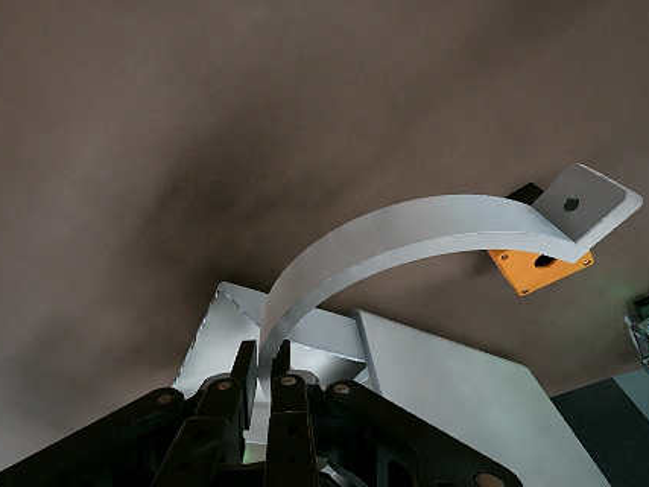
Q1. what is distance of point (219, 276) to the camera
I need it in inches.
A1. 14.7

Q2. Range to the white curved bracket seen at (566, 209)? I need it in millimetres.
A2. 114

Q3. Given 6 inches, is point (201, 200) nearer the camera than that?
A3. no

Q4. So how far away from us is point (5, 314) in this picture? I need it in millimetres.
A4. 380

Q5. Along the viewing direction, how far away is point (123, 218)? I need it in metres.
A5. 0.310

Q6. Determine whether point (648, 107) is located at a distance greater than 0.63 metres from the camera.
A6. no

